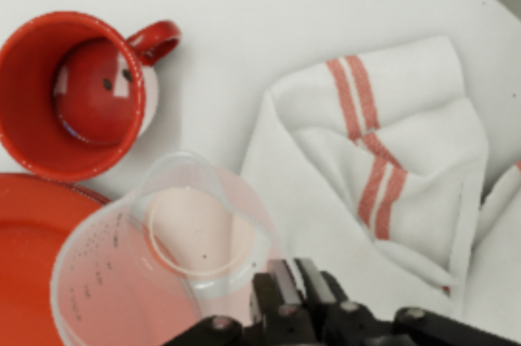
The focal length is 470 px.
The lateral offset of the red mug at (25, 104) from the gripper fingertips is 13.9 centimeters left.
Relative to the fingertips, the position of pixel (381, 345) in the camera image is lower.
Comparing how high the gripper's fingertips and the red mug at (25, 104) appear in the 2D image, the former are lower.
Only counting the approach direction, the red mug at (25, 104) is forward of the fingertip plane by 12.8 centimeters.
